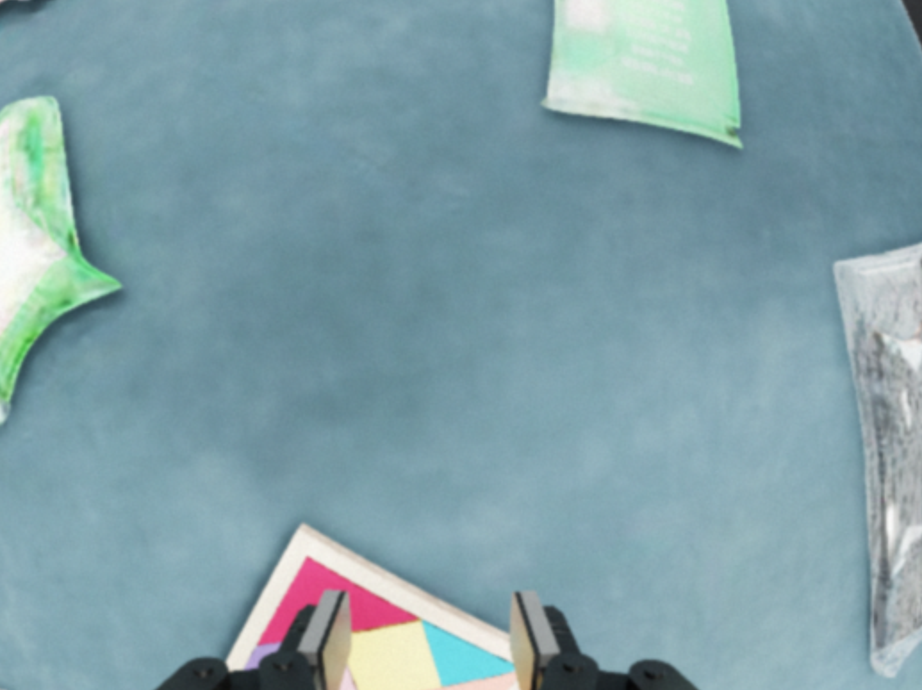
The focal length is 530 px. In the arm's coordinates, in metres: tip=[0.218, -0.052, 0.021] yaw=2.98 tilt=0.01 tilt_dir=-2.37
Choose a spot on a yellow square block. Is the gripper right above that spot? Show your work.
Yellow square block: pixel (373, 664)
Where the gripper would land: (431, 558)
Offset right in the picture: about -0.024 m
Offset up in the picture: about -0.045 m
Picture right, in the arm's axes = (cos(yaw), sin(yaw)) = (cos(2.98), sin(2.98)) = (-0.987, 0.161)
Picture up, in the arm's axes = (-sin(yaw), cos(yaw)) = (-0.161, -0.987)
Move = offset right * picture right + offset up * picture up = -0.024 * (-0.987, 0.161) + (-0.045) * (-0.161, -0.987) = (0.031, 0.041) m
Goal = tip + move = (0.218, -0.052) + (0.031, 0.041) = (0.249, -0.011) m
Distance to move = sqrt(0.031^2 + 0.041^2) = 0.051 m
Lined up (within 0.02 m)? 0.051 >= 0.02, so no
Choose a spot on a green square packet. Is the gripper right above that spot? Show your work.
Green square packet: pixel (682, 56)
Where the gripper would land: (431, 558)
Offset right in the picture: about 0.105 m
Offset up in the picture: about 0.209 m
Picture right, in the arm's axes = (cos(yaw), sin(yaw)) = (cos(2.98), sin(2.98)) = (-0.987, 0.161)
Picture up, in the arm's axes = (-sin(yaw), cos(yaw)) = (-0.161, -0.987)
Move = offset right * picture right + offset up * picture up = 0.105 * (-0.987, 0.161) + 0.209 * (-0.161, -0.987) = (-0.137, -0.189) m
Goal = tip + move = (0.218, -0.052) + (-0.137, -0.189) = (0.081, -0.241) m
Distance to move = sqrt((-0.137)^2 + (-0.189)^2) = 0.233 m
Lined up (within 0.02 m)? 0.233 >= 0.02, so no
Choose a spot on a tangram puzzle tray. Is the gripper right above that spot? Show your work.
Tangram puzzle tray: pixel (304, 544)
Where the gripper would land: (431, 558)
Offset right in the picture: about -0.048 m
Offset up in the picture: about 0.008 m
Picture right, in the arm's axes = (cos(yaw), sin(yaw)) = (cos(2.98), sin(2.98)) = (-0.987, 0.161)
Picture up, in the arm's axes = (-sin(yaw), cos(yaw)) = (-0.161, -0.987)
Move = offset right * picture right + offset up * picture up = -0.048 * (-0.987, 0.161) + 0.008 * (-0.161, -0.987) = (0.046, -0.016) m
Goal = tip + move = (0.218, -0.052) + (0.046, -0.016) = (0.264, -0.068) m
Distance to move = sqrt(0.046^2 + (-0.016)^2) = 0.049 m
Lined up (within 0.02 m)? 0.049 >= 0.02, so no
